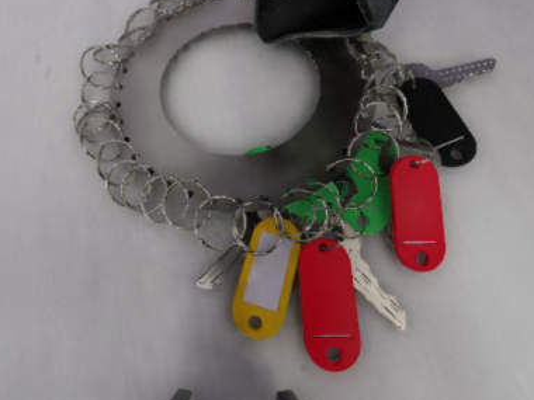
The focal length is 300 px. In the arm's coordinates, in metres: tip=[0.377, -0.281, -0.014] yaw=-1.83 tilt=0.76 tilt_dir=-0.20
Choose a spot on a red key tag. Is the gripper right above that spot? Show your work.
Red key tag: at (321, 284)
Where the gripper would land: (237, 370)
Offset right in the picture ≈ 0.034 m
Offset up in the picture ≈ 0.032 m
Picture right, in the arm's axes = (cos(yaw), sin(yaw)) = (cos(-1.83), sin(-1.83)) = (-0.256, -0.967)
Picture up, in the arm's axes = (-sin(yaw), cos(yaw)) = (0.967, -0.256)
Move = offset right * picture right + offset up * picture up = 0.034 * (-0.256, -0.967) + 0.032 * (0.967, -0.256) = (0.022, -0.041) m
Target = tip + move = (0.377, -0.281) + (0.022, -0.041) = (0.399, -0.322) m
Length of the move = sqrt(0.022^2 + (-0.041)^2) = 0.047 m
Lined up (within 0.02 m)? 0.047 >= 0.02, so no
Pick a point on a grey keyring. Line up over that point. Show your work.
Grey keyring: at (232, 10)
Where the gripper would land: (237, 370)
Offset right in the picture ≈ -0.003 m
Offset up in the picture ≈ 0.183 m
Picture right, in the arm's axes = (cos(yaw), sin(yaw)) = (cos(-1.83), sin(-1.83)) = (-0.256, -0.967)
Picture up, in the arm's axes = (-sin(yaw), cos(yaw)) = (0.967, -0.256)
Move = offset right * picture right + offset up * picture up = -0.003 * (-0.256, -0.967) + 0.183 * (0.967, -0.256) = (0.178, -0.044) m
Target = tip + move = (0.377, -0.281) + (0.178, -0.044) = (0.555, -0.325) m
Length of the move = sqrt(0.178^2 + (-0.044)^2) = 0.183 m
Lined up already (within 0.02 m)? 0.183 >= 0.02, so no
